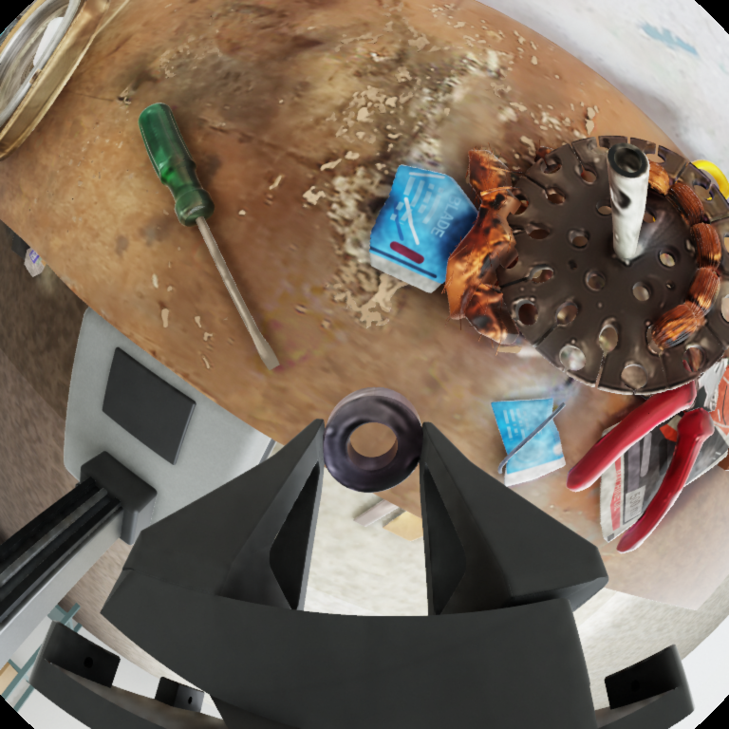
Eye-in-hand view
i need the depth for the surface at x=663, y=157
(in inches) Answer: Approx. 4.2 in
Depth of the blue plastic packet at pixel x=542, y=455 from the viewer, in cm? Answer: Approx. 19.0 cm
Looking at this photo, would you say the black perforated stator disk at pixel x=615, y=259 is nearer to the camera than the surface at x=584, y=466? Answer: Yes
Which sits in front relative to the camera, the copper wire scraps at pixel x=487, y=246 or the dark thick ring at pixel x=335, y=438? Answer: The dark thick ring
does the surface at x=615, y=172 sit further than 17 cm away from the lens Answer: No
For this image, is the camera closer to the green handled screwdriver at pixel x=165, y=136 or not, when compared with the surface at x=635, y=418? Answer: Yes
